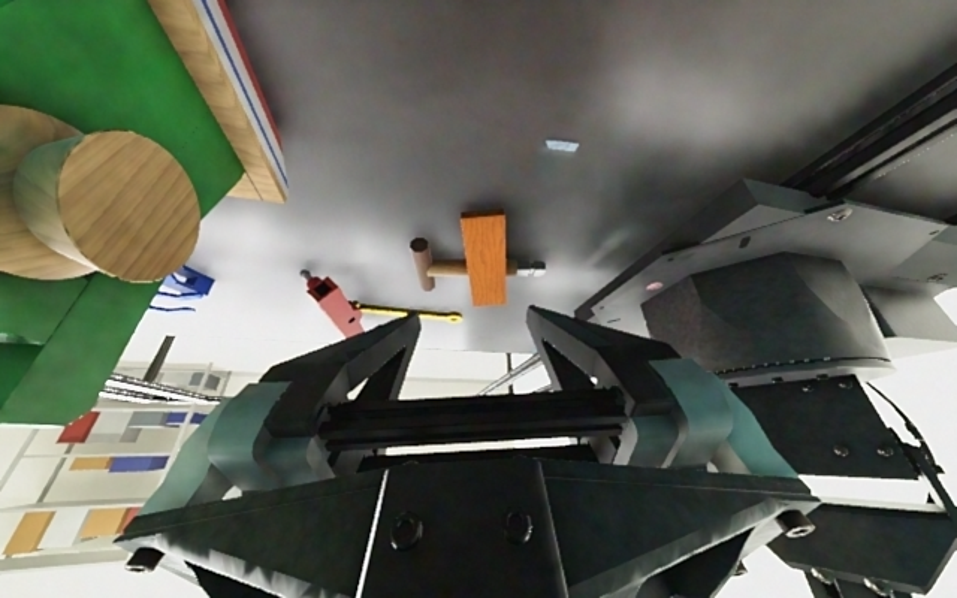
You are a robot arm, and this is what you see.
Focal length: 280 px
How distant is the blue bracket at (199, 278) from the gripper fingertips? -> 0.279m
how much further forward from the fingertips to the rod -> 0.147m
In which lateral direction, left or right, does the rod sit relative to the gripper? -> left
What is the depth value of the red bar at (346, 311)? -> 0.285m
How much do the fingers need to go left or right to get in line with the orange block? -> right 0.013m
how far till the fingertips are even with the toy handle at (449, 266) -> 0.089m
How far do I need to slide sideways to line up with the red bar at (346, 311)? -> left 0.126m
